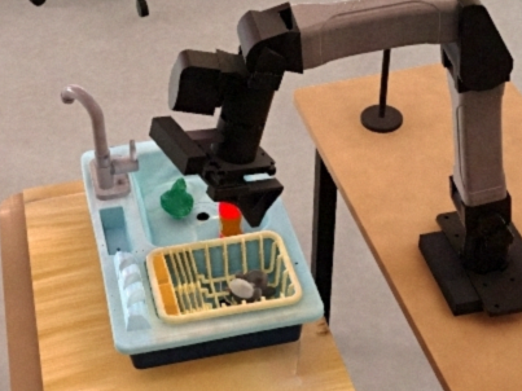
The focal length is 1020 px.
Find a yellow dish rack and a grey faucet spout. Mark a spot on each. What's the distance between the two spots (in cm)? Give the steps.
Yellow dish rack: at (166, 286), depth ≈ 132.5 cm
Grey faucet spout: at (117, 166), depth ≈ 144.5 cm
Difference in the image plane ≈ 17.3 cm
Depth difference = 144.5 − 132.5 = 12.0 cm
Straight-line distance = √(difference in the image plane² + depth difference²) = √(17.3² + 12.0²) = 21.1 cm
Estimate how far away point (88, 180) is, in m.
1.50
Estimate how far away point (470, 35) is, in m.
1.14
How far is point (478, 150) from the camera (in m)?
1.28
